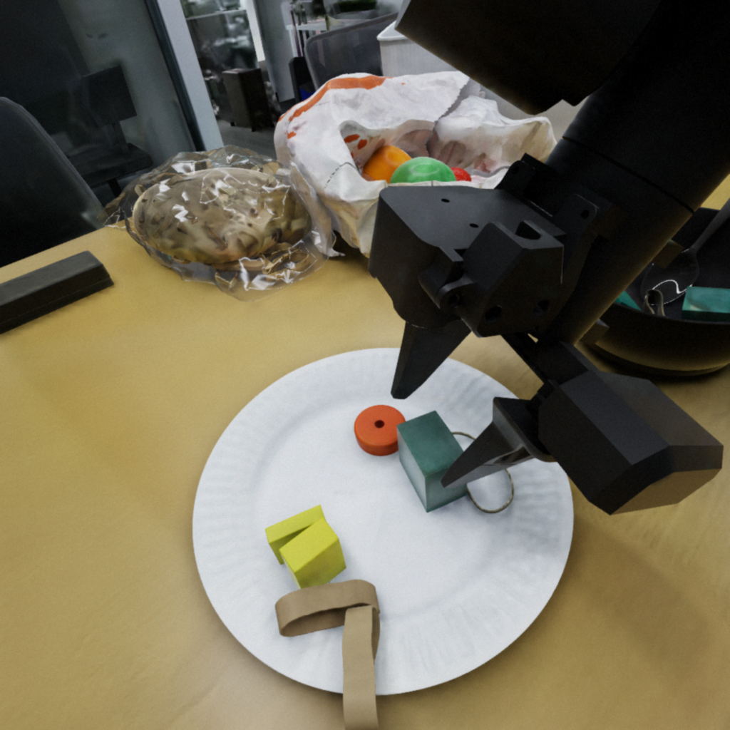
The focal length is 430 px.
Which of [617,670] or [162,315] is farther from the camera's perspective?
[162,315]

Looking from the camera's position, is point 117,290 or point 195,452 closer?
point 195,452

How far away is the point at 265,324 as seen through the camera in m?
0.422

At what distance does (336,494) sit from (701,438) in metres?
0.193

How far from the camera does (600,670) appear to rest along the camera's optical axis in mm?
200

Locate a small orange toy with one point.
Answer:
(371, 430)

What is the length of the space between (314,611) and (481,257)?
0.176 metres

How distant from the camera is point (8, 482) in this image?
0.315 metres

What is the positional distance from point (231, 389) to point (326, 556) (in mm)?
184

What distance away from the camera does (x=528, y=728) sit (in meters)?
0.187

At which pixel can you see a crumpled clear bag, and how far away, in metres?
[265,227], 0.451 metres

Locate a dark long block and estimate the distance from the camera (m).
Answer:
(40, 293), 0.465 m

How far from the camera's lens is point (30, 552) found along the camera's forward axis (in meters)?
0.272

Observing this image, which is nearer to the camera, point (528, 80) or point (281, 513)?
point (528, 80)

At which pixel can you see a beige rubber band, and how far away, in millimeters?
(363, 640), 188 millimeters

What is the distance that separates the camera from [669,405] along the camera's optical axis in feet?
0.521

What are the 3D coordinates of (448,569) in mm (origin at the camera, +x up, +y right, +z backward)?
(-111, 45, -235)

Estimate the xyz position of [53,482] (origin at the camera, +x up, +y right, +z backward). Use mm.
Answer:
(-84, -223, -310)

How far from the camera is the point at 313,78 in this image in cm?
85.2

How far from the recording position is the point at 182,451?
1.044 feet

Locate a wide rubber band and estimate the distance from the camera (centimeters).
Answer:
(304, 611), 20.2 centimeters

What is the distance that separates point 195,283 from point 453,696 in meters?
0.448

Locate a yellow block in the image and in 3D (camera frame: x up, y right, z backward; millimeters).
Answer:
[304,554], at (-94, -30, -216)
